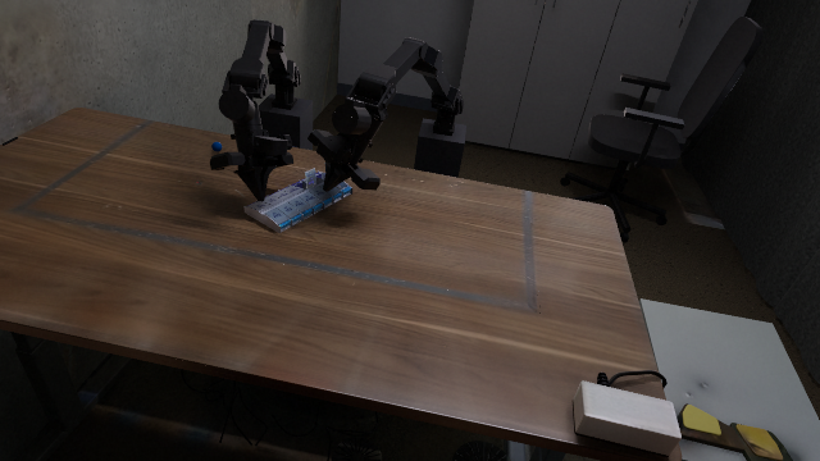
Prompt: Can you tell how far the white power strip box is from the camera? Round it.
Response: About 75 cm.

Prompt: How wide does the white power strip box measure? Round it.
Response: About 8 cm.

